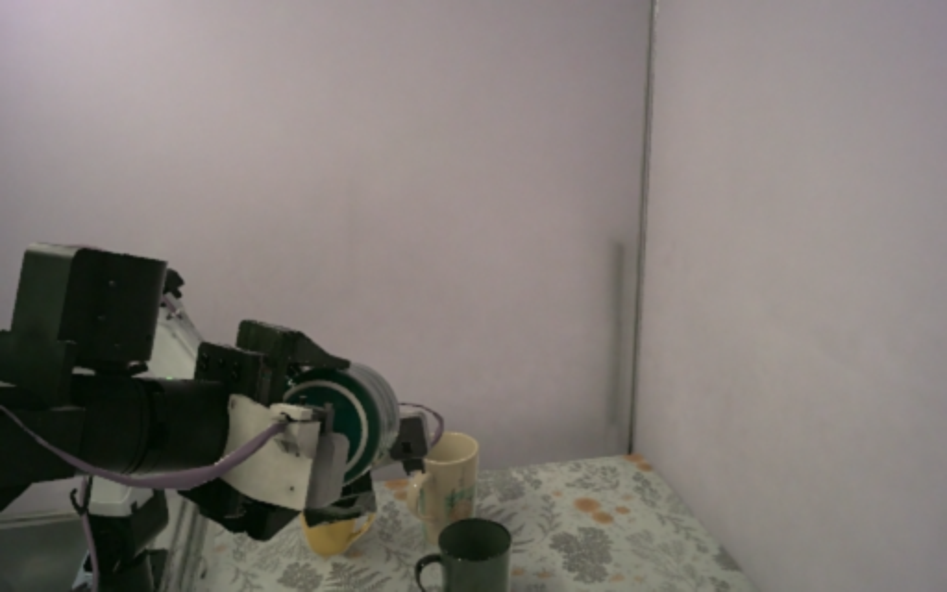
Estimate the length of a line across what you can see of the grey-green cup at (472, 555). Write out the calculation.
True size ≈ 10.3 cm
Opposite edges: (425, 555), (510, 555)
Size in pixels = 510 - 425 = 85 px
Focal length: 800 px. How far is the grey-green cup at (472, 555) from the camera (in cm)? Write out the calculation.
Depth = focal length × true size / size in pixels = 800 × 10.3 / 85 = 96.9 cm
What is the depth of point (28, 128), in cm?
107.3
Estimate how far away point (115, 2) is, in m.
1.052
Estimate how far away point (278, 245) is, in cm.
117.9
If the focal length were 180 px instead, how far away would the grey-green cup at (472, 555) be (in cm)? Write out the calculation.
Depth = focal length × true size / size in pixels = 180 × 10.3 / 85 = 21.8 cm
